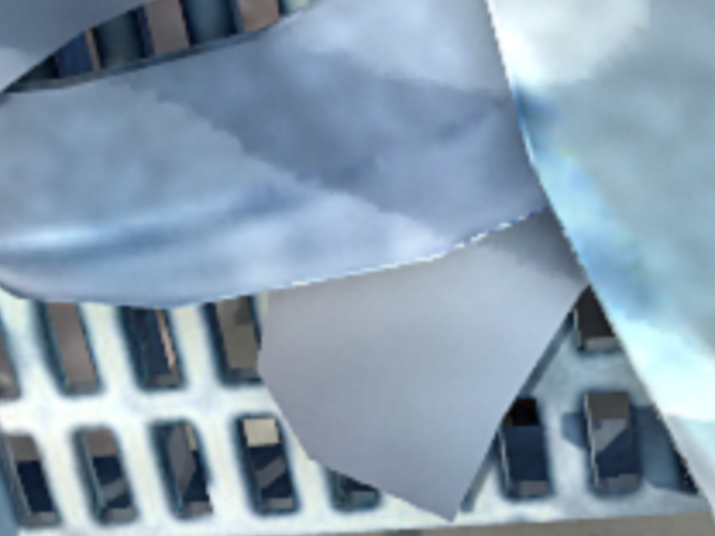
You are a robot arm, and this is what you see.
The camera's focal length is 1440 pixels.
- Estimate the camera's range to point column 15, row 201. Use centimetres. Roughly is fine. Return JSON.
- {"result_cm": 30}
- Estimate the camera's range to point column 627, row 310. Use centimetres. Roughly is fine. Return JSON.
- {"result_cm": 29}
- Estimate the camera's range to point column 610, row 159. Use centimetres. Roughly is fine. Return JSON.
- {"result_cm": 27}
- Estimate the camera's range to point column 482, row 1. Use centimetres. Roughly is fine. Return JSON.
- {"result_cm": 27}
- Estimate the camera's range to point column 235, row 221. Use centimetres. Roughly is fine. Return JSON.
- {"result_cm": 30}
